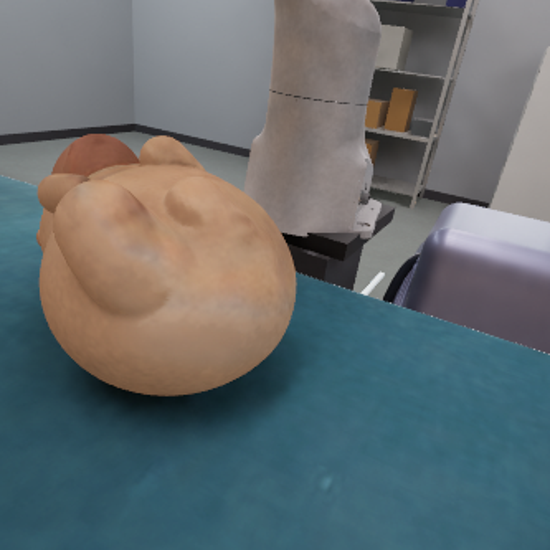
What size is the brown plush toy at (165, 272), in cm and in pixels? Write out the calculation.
Physical span ≈ 15.1 cm
Edges: (165, 135), (165, 395)
Span in the image = 395 - 135 = 260 px
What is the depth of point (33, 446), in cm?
22.5
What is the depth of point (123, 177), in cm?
23.7
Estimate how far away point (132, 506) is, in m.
0.203
